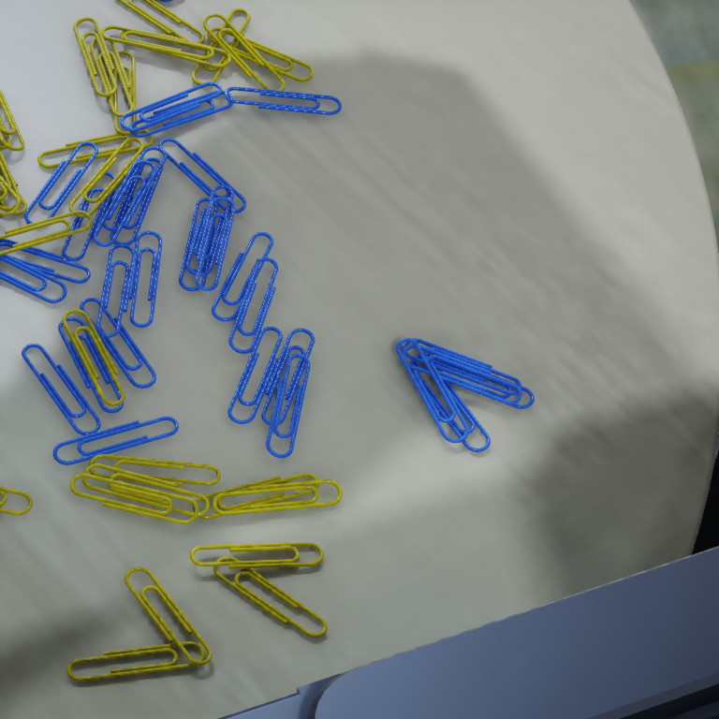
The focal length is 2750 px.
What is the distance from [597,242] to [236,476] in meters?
0.20

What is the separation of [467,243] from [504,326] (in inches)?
1.77

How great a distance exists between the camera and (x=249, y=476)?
1054mm

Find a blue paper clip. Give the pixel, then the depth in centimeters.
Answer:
(41, 252), 111.1 centimeters

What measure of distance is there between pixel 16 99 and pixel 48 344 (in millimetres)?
133

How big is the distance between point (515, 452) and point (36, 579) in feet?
0.64

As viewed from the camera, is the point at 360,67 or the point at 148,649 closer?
the point at 148,649

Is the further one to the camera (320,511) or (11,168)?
(11,168)

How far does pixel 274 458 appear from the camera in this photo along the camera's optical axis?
3.479 ft

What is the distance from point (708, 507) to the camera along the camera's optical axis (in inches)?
54.84

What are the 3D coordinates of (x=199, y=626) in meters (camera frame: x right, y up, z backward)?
(-0.059, -0.098, -1.010)

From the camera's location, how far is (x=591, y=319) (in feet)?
3.67

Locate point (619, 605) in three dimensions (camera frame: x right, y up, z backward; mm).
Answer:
(70, -66, -740)

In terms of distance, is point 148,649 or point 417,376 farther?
point 417,376

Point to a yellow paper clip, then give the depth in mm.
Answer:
(271, 488), 1047 mm

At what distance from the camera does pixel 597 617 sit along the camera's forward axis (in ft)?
2.42

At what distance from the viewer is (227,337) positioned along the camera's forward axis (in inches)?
43.11

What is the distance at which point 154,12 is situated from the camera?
120.3 centimetres

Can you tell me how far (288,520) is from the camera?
41.06 inches
